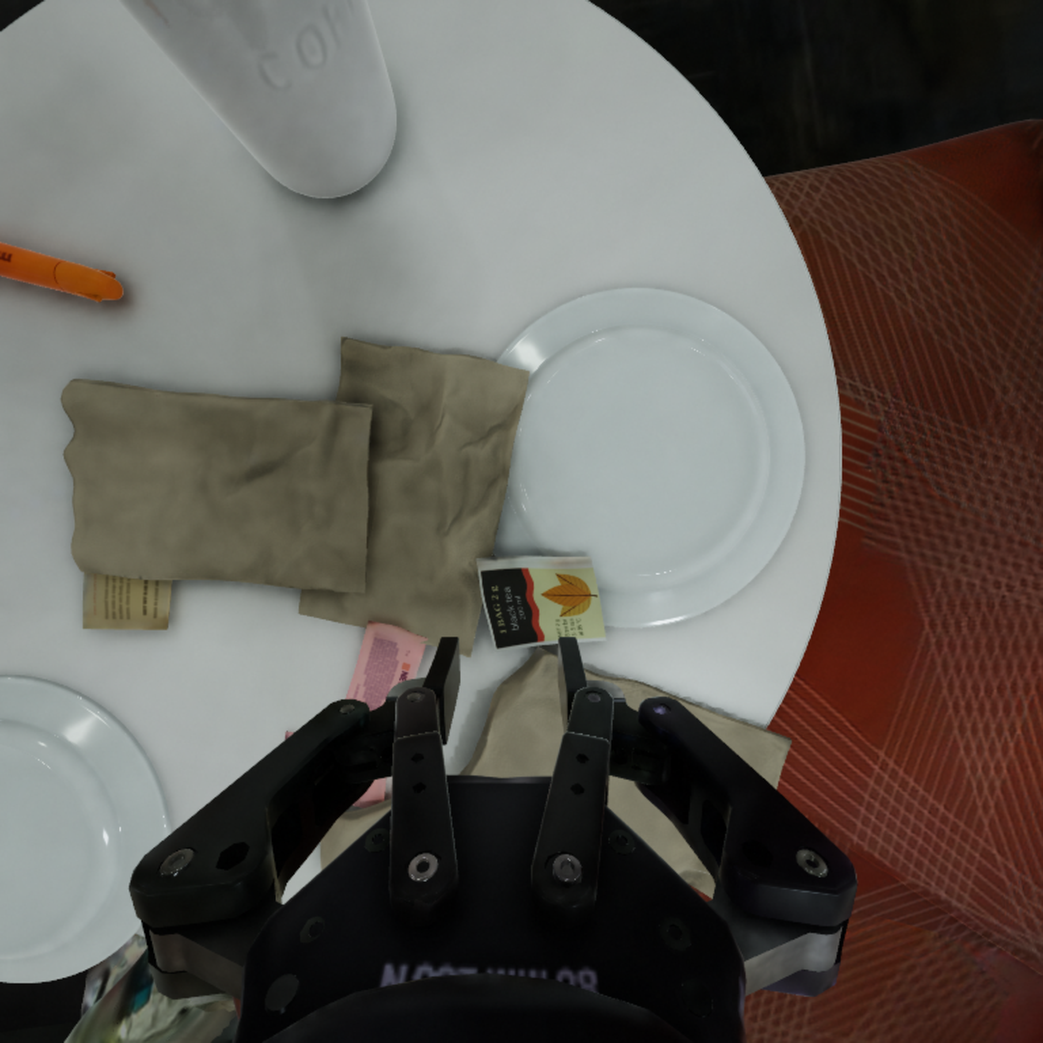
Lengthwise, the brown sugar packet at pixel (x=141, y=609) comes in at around 49 millimeters.
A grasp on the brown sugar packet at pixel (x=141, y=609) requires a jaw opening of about 30 millimeters.
